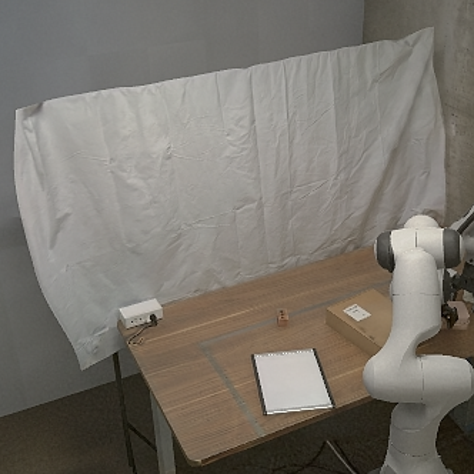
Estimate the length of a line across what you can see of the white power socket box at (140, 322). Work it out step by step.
Real size: about 13.4 cm
Edges: (125, 327), (162, 316)
Size in the image = sqrt((162 - 125)^2 + (327 - 316)^2) = 39 px
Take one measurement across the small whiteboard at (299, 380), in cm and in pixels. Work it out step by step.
Real size: about 21.2 cm
Edges: (257, 385), (325, 378)
Size in the image = sqrt((325 - 257)^2 + (385 - 378)^2) = 68 px
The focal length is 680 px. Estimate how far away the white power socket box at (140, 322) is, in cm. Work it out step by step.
Depth = focal length * real size / size in the image = 680 * 13.4 / 39 = 233.6 cm
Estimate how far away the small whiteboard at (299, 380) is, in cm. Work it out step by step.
Depth = focal length * real size / size in the image = 680 * 21.2 / 68 = 212.0 cm
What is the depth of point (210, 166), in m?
2.331
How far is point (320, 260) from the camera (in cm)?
274.1
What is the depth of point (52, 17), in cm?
262.3
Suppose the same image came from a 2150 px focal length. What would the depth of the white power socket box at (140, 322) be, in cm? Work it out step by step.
Depth = focal length * real size / size in the image = 2150 * 13.4 / 39 = 738.7 cm
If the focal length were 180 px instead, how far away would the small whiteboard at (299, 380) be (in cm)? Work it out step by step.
Depth = focal length * real size / size in the image = 180 * 21.2 / 68 = 56.1 cm
